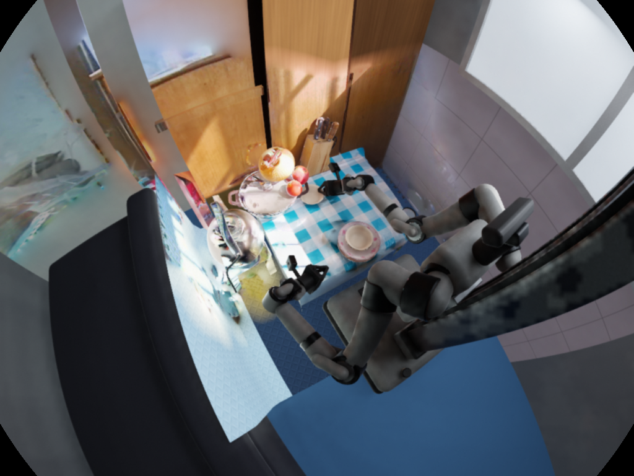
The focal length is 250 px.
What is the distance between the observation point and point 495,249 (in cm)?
41.1

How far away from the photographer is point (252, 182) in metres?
1.079

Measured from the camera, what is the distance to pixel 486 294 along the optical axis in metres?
0.455

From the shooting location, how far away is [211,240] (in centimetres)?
92.7

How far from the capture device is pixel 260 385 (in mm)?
928

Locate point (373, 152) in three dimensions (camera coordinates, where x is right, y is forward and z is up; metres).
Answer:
(0.341, 1.455, 0.522)

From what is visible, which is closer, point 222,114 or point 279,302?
point 279,302

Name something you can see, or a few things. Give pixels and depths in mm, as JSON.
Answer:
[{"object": "round yellow ball", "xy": [279, 163], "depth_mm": 966}, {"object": "steel kettle", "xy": [236, 245], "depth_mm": 888}, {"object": "steel pot", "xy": [238, 197], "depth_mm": 1066}, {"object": "wooden cabinet door", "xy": [397, 40], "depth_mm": 794}, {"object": "red package", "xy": [203, 217], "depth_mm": 1194}, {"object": "light blue mat", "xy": [231, 354], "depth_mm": 813}]

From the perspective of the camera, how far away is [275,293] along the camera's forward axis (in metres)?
0.704

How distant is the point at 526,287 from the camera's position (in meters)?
0.341

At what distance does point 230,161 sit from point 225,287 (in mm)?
611

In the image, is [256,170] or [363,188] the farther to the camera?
[256,170]

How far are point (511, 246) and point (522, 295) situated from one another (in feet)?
0.317

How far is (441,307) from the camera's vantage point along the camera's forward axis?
0.447 m

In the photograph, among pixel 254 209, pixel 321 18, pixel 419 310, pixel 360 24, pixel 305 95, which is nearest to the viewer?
pixel 419 310

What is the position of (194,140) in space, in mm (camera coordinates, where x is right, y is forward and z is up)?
(-454, 818, 362)

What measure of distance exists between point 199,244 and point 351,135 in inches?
38.02

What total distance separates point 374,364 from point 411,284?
0.578 meters
